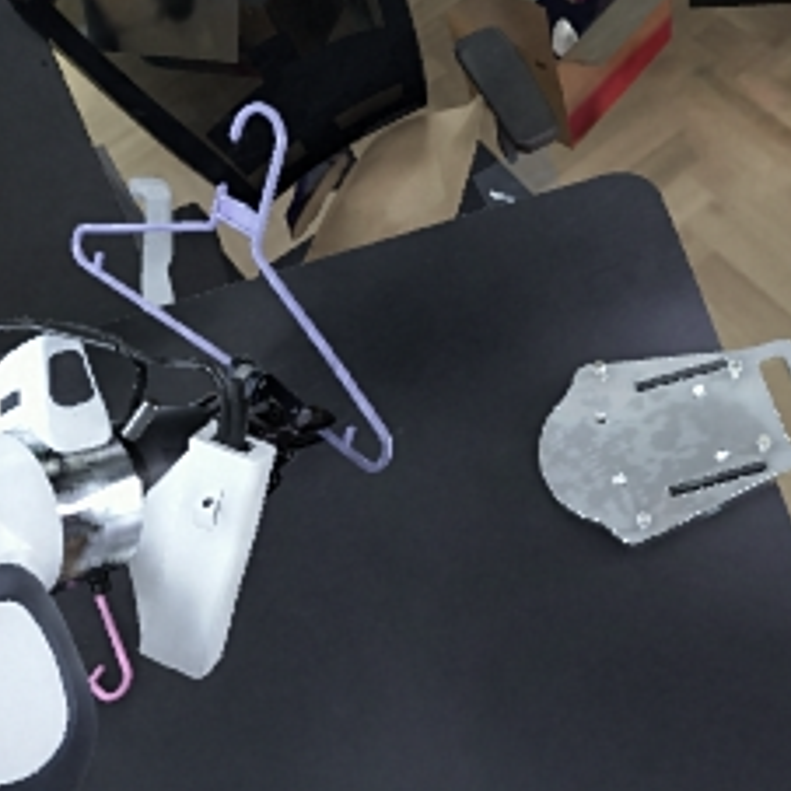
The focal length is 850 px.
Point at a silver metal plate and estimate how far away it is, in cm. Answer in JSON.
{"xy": [740, 411], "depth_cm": 82.5}
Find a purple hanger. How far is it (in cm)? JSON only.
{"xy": [239, 222], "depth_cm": 63.7}
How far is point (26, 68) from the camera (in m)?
1.187
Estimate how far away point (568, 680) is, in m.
0.754
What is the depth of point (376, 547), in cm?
85.5
